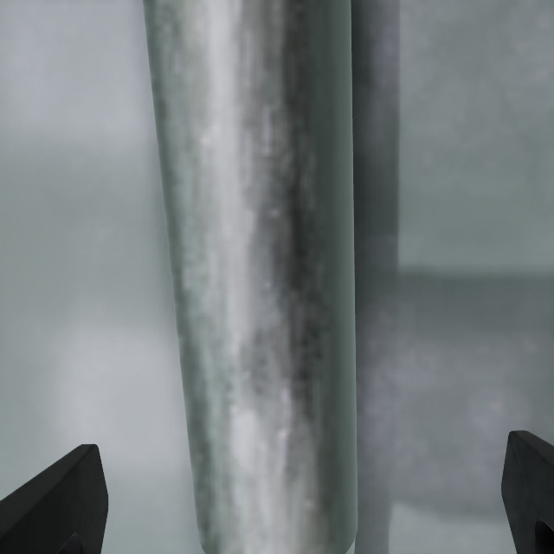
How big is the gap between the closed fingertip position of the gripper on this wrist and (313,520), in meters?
0.032

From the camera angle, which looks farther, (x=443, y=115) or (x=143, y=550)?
(x=143, y=550)

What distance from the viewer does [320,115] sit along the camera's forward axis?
0.115 meters

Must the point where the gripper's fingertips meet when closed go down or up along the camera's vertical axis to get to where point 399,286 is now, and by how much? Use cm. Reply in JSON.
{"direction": "up", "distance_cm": 3.1}

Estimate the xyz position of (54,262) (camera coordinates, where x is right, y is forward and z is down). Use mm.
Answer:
(-58, 168, -4)

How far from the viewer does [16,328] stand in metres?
0.175

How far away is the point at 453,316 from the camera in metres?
0.159

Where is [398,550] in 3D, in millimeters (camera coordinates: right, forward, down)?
(35, 183, 78)

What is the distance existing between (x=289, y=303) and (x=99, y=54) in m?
0.078

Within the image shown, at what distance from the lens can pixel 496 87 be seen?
142 mm

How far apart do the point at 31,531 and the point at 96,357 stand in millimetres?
95

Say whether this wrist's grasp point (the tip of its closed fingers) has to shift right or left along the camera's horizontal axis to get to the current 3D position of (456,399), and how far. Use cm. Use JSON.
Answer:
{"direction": "right", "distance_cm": 4.2}

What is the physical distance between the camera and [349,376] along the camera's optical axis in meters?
0.137

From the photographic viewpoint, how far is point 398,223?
154mm

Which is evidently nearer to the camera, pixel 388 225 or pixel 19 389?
pixel 388 225

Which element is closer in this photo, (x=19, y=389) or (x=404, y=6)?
(x=404, y=6)

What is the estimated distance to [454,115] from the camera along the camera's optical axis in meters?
0.145

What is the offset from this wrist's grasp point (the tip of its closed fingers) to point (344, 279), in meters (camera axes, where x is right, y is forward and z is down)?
(0.009, 0.017, -0.033)

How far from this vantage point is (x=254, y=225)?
11.6 centimetres

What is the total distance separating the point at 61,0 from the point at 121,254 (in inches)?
2.41

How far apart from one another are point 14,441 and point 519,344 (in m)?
0.144

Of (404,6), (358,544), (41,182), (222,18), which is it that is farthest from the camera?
(358,544)

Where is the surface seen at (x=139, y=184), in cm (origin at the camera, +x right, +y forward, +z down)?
(-3.4, 15.8, -2.3)

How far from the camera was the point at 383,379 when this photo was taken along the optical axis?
0.547 ft

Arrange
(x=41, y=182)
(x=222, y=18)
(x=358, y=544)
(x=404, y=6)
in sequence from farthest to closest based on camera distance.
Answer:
(x=358, y=544) → (x=41, y=182) → (x=404, y=6) → (x=222, y=18)

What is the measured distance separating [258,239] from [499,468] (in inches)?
3.99

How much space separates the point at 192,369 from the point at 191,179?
0.040 m
